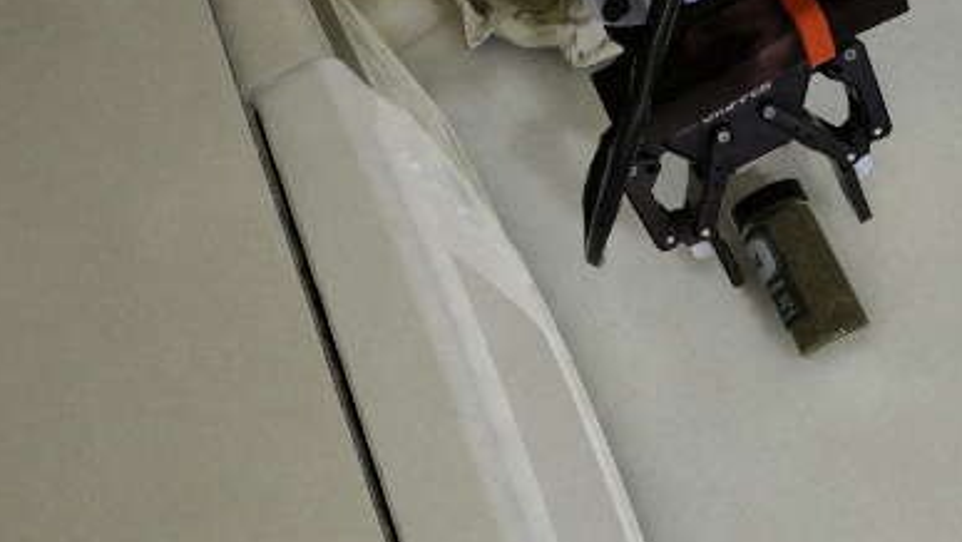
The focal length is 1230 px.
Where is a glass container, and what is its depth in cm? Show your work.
Pixel: (826, 289)
Endpoints: (770, 208), (840, 347)
Apparent span = √((840 − 770)² + (347 − 208)²) = 156 px
Actual span ≈ 8.5 cm
Distance from the camera = focal length × actual span / apparent span = 1230 × 8.5 / 156 = 67.0 cm
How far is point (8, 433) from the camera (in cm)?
43.0
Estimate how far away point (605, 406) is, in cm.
70.8
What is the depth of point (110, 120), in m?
0.451
